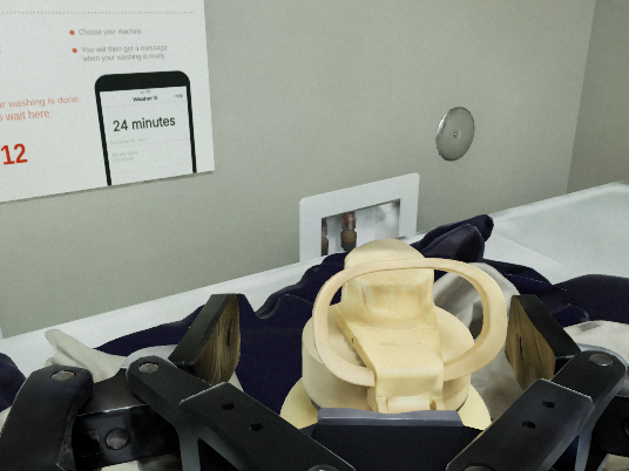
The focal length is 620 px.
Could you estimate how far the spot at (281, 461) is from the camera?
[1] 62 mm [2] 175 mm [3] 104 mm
3
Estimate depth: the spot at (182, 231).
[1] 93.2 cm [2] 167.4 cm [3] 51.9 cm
1
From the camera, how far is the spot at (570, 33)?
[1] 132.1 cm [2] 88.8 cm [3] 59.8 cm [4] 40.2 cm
1
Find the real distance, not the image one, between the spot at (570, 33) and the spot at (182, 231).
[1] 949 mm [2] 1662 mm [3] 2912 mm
1
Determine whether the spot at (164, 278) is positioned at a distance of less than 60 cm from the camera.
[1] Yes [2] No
2
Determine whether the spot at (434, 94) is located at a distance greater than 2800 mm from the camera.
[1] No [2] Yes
1
